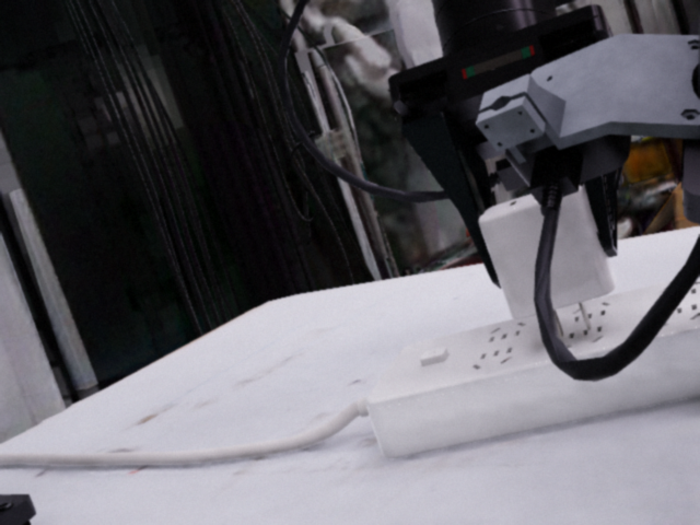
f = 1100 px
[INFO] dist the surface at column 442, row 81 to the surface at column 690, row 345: 6.3 inches
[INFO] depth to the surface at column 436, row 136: 19.4 inches
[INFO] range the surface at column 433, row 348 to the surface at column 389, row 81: 5.4 inches
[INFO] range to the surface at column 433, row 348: 21.8 inches
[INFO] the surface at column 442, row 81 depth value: 19.8 inches
